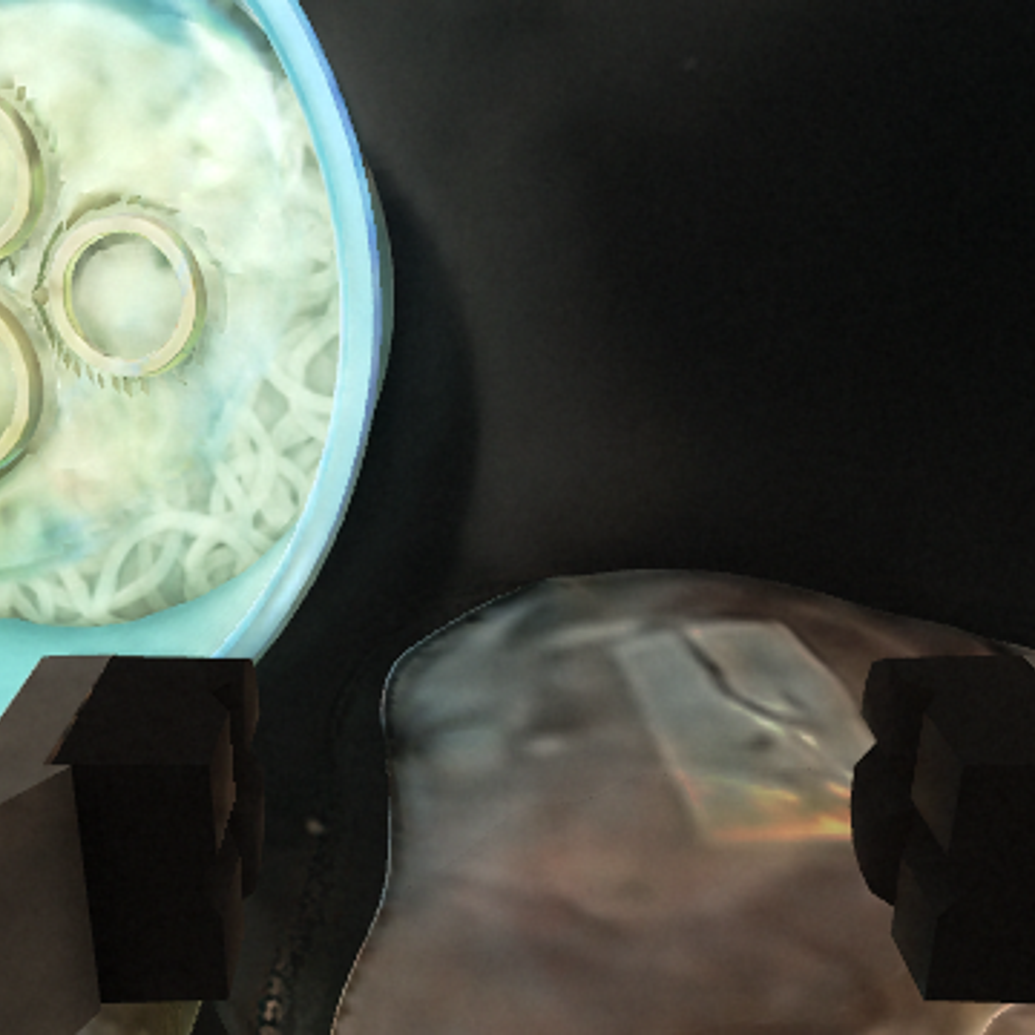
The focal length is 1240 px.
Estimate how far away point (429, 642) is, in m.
0.281
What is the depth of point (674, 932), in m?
0.174
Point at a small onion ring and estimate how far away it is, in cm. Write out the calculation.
Pixel: (173, 245)
Edge pixels: (127, 212), (127, 376)
Apparent span = 376 - 212 = 164 px
Real span ≈ 3.3 cm
Distance = focal length · real span / apparent span = 1240 · 3.3 / 164 = 25.0 cm
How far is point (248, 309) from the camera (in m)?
0.254
